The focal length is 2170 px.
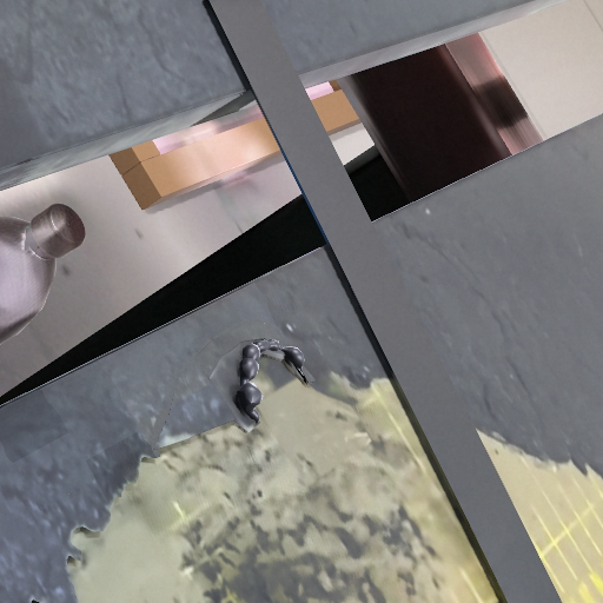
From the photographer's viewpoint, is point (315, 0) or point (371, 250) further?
point (315, 0)

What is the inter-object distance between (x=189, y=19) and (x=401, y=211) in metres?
0.086

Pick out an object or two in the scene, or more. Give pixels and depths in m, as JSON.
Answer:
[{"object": "dark grey lumpy strip", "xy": [236, 396], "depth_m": 0.511}, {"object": "steel ruler", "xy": [438, 395], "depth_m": 0.581}]

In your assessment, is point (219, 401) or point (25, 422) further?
point (219, 401)

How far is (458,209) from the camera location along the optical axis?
647 mm

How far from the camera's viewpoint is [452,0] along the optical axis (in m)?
0.716

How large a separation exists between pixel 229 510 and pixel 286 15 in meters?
0.186

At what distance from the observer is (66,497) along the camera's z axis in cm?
44.8

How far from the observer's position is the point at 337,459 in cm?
53.3

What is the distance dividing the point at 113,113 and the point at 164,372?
7.4 centimetres

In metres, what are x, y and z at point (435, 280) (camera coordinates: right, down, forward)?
(0.038, -0.006, 0.615)

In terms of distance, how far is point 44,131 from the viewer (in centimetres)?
50.7

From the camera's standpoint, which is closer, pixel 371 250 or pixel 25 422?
pixel 25 422

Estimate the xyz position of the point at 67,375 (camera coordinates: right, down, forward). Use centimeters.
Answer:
(-5.1, 1.6, 47.0)

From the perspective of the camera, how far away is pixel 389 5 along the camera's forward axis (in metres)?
0.678

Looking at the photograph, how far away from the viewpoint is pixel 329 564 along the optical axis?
1.672ft

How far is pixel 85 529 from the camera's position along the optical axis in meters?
0.450

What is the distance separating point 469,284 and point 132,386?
0.172m
